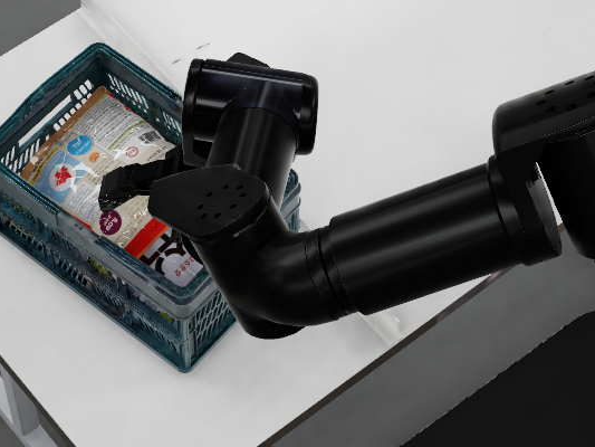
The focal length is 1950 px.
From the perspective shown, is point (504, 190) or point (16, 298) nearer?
point (504, 190)

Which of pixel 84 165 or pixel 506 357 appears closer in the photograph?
pixel 84 165

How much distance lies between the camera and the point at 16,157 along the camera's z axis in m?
2.177

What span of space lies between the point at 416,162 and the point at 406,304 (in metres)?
0.193

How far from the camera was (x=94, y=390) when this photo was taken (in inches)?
84.24

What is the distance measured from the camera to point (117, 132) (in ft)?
7.147

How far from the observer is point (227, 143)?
5.719 feet

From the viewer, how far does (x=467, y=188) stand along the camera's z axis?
4.975ft

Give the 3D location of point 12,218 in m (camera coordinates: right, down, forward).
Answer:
(-0.318, -0.006, 2.171)

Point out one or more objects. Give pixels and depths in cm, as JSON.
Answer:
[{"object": "dark teal crate", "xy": [207, 324], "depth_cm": 213.1}]

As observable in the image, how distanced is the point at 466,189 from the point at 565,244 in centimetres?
164.4

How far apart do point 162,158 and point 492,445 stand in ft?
2.340

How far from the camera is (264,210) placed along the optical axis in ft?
5.180

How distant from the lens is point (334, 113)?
2339 mm

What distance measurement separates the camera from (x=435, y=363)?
3.012 metres

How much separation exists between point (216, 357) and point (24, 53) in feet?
1.579

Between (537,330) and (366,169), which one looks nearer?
(366,169)

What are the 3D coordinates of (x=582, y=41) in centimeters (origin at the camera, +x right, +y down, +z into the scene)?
(35.2, -22.4, 240.2)
